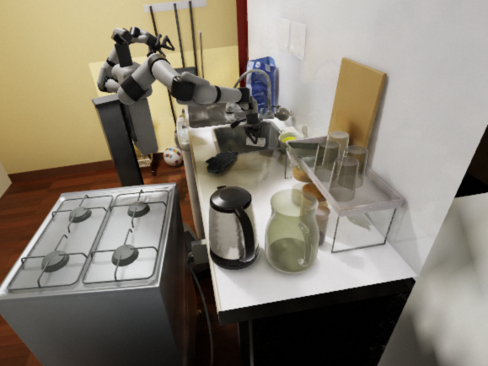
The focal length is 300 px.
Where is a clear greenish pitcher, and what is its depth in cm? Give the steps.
Position in the image: (284, 227)
Opposite edges: (292, 188), (292, 273)
Size in pixels = 273 - 188 = 85 px
Actual size: about 22.7 cm
Depth = focal length * actual size / size in pixels = 300 * 22.7 / 85 = 80.1 cm
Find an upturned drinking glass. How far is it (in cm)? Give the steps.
Position in the image: (341, 177)
Opposite edges: (340, 201), (346, 156)
Size in pixels = sqrt((346 - 340)^2 + (201 - 156)^2) = 45 px
Actual size: about 12.5 cm
Depth = focal length * actual size / size in pixels = 300 * 12.5 / 45 = 83.3 cm
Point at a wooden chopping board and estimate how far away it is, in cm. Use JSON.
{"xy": [363, 92], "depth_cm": 90.1}
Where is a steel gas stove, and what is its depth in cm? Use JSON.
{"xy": [104, 244], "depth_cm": 108.0}
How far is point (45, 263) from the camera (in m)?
1.002
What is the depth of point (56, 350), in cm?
108.0
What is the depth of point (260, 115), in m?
1.571
